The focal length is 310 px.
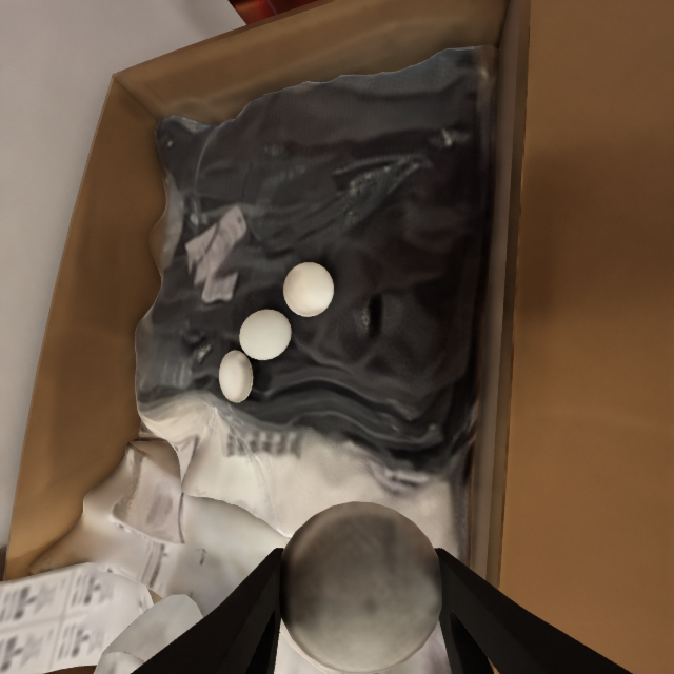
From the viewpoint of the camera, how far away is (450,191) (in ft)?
0.72

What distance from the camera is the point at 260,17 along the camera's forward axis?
351 millimetres

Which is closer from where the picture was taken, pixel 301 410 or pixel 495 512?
pixel 495 512

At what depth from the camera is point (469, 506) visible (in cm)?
21.8

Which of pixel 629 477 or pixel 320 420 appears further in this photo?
pixel 320 420

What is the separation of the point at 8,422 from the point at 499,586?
419 mm

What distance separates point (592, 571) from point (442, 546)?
87mm

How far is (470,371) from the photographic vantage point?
0.22 m

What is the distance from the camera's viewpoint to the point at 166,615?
0.25 meters

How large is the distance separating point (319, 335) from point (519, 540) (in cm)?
17.6

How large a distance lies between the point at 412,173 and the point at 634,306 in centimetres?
17.8

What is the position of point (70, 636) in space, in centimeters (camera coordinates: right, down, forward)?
(-24.6, 27.6, 28.1)

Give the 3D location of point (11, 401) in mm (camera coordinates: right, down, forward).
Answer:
(-311, 62, 291)

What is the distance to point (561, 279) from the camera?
15.7cm

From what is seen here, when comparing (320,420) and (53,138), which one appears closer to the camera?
(320,420)

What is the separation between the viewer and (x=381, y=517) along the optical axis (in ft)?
0.28

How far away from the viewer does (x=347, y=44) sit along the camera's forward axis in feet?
0.80
